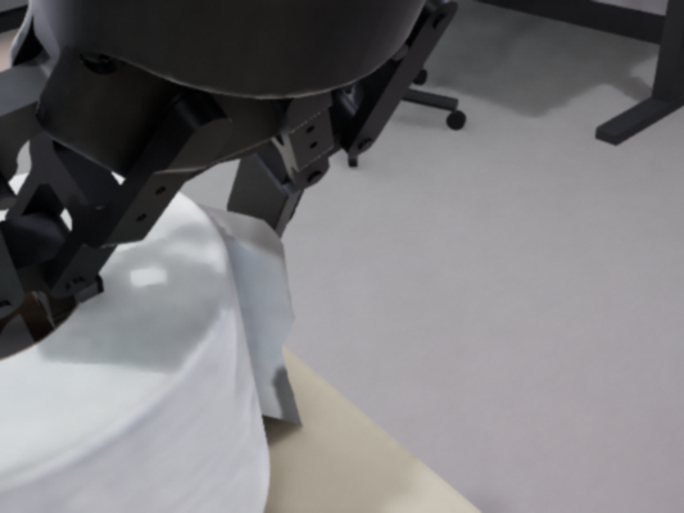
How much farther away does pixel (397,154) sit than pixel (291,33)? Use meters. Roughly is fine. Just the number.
2.0
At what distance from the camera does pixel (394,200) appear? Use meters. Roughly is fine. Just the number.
1.9
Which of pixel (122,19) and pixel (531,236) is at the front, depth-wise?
pixel (122,19)
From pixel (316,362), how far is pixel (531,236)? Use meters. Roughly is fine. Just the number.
0.6
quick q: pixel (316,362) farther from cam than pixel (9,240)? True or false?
True.
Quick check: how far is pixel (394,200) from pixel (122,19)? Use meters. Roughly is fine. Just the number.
1.8
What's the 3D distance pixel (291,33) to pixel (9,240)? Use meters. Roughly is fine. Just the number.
0.1
